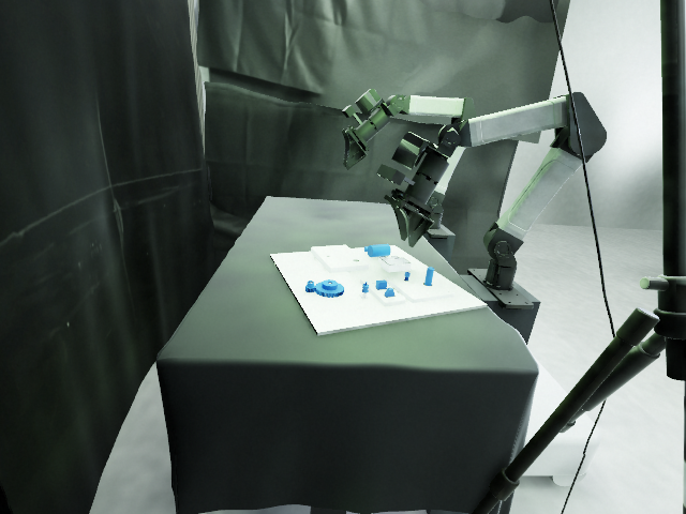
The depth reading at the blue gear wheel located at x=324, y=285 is 733 mm.
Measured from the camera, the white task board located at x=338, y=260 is 884 mm away.
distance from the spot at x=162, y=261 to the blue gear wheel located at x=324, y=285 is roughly 1175 mm
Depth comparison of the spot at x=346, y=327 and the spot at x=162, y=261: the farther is the spot at x=162, y=261.
